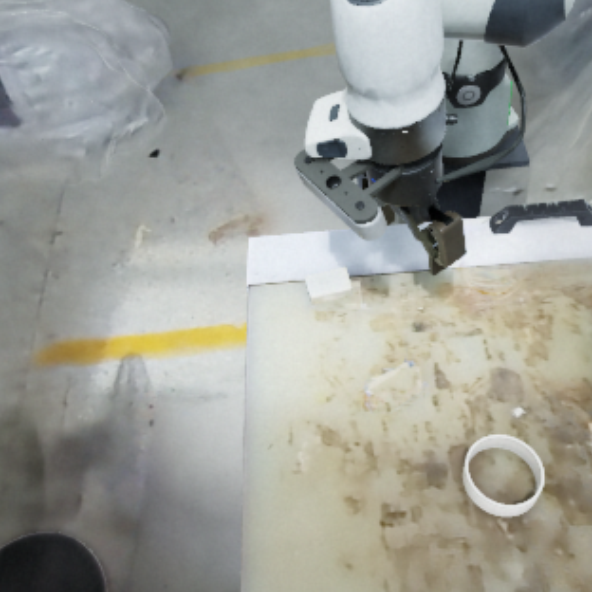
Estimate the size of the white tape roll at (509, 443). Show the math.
True size ≈ 8.7 cm
Opposite edges: (462, 475), (544, 475)
Size in the image = 544 - 462 = 82 px
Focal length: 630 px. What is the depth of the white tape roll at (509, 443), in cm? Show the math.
Distance from the camera = focal length · true size / size in the image = 630 · 8.7 / 82 = 66.8 cm
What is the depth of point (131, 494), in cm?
171.5
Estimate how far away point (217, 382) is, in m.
1.881
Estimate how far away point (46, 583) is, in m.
1.578
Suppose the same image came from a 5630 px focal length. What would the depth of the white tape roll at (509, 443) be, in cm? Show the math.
Distance from the camera = focal length · true size / size in the image = 5630 · 8.7 / 82 = 597.3 cm
